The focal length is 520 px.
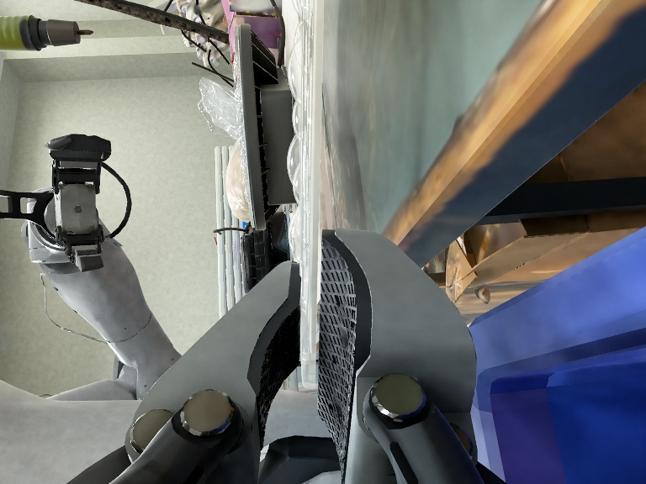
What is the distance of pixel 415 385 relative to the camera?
7.7 cm

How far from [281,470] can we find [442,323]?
1.270ft

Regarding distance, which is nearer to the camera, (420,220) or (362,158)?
(420,220)

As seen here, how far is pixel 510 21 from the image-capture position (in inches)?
3.47

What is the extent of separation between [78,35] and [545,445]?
59.5 cm

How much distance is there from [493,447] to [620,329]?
0.082m

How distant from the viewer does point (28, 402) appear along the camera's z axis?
1.533 feet

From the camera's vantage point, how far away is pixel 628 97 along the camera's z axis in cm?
71.2

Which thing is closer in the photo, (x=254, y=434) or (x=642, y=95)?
(x=254, y=434)

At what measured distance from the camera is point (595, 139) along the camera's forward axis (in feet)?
2.218

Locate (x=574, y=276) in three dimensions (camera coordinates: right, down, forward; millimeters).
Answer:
(53, 7, 109)

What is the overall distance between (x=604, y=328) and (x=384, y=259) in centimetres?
4.6

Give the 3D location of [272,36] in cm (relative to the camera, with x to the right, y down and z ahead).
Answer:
(-6.0, -24.4, 61.9)

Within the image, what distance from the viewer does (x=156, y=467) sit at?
0.233 ft

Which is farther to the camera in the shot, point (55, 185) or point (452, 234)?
point (55, 185)

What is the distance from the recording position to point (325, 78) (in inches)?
12.97

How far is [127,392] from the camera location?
82.7 cm
